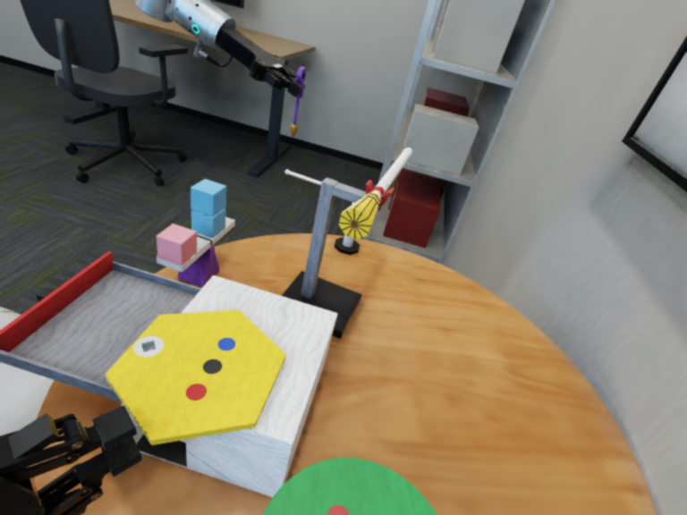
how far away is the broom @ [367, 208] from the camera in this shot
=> approx. 34.4 cm
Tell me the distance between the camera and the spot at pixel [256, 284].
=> approx. 52.1 cm
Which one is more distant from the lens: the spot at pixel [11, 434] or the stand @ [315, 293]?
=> the stand @ [315, 293]
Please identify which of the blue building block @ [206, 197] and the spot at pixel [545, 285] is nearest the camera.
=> the blue building block @ [206, 197]
